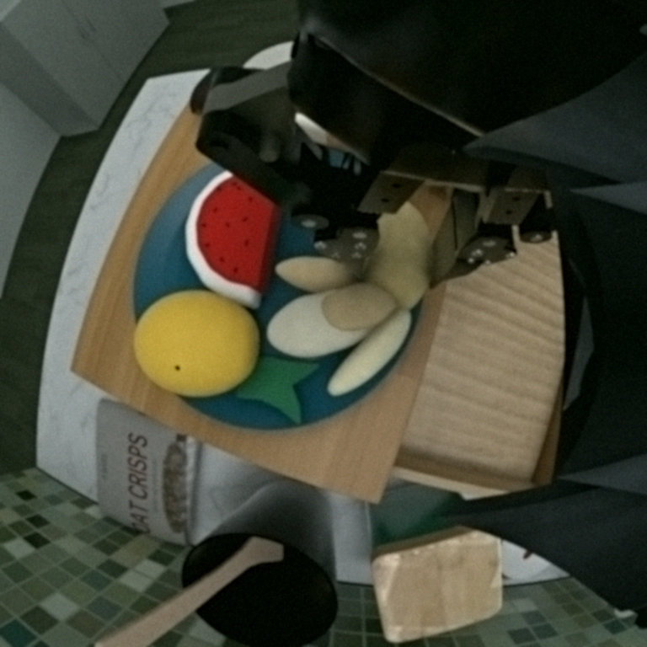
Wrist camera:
(1) Is the surface at <300, 383> set back farther from the camera than the beige toy food @ <301, 328>? True or false?
Solution: true
(2) Camera distance of the surface at <467, 312>? Give it in m.
Solution: 0.358
(3) How far is the yellow toy lemon @ <182, 332> from me, looking through this camera? Give it in m.
Solution: 0.205
(4) Which object has the greater depth, the surface at <220, 623> or the surface at <228, 133>?
Solution: surface at <220, 623>
(5) Determine whether the surface at <437, 11> or the surface at <227, 289> is closer to the camera.
Solution: surface at <437, 11>
(6) Tell me how far it is between the beige toy food @ <301, 328> and the surface at <220, 623>. Give it in m.
Solution: 0.275
(7) Depth to the wooden utensil @ <190, 601>, please. Give it in m.
Solution: 0.191
(8) does the surface at <262, 364> exceed 0.53 meters in distance from the camera
True or false?
Solution: false
